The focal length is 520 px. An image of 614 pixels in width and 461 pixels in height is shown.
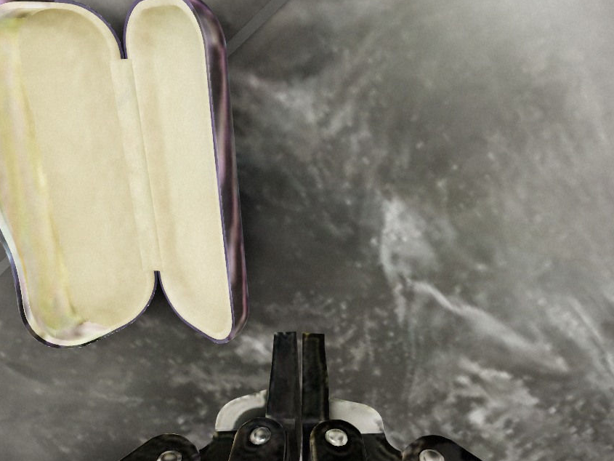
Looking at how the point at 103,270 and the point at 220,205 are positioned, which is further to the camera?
the point at 103,270

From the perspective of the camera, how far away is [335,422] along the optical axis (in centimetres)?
11.6

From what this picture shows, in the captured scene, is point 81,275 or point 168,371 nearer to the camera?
point 81,275

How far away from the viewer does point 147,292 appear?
268 millimetres

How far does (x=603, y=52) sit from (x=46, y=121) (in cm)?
25.1

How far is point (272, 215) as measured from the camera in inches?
10.38

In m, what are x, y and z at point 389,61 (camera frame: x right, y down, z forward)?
(0.038, -0.077, 0.236)

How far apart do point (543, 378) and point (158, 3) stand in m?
0.278

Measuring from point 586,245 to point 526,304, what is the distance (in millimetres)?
43

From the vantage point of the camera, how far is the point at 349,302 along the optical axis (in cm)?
28.2

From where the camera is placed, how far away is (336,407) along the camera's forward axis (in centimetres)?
13.0

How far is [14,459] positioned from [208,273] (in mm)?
188

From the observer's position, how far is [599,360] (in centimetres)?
29.6

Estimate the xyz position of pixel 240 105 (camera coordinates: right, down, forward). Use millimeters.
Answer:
(-32, -59, 243)

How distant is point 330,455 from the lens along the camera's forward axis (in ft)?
0.353

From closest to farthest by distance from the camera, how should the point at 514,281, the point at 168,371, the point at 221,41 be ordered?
the point at 221,41
the point at 514,281
the point at 168,371

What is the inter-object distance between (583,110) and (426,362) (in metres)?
0.154

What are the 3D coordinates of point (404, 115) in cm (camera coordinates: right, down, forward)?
(4.6, -5.4, 24.6)

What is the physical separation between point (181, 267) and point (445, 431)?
184 mm

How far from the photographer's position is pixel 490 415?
30.9 centimetres

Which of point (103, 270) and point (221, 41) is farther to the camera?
point (103, 270)

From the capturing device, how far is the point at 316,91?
0.791 ft

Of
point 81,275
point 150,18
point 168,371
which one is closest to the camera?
point 150,18
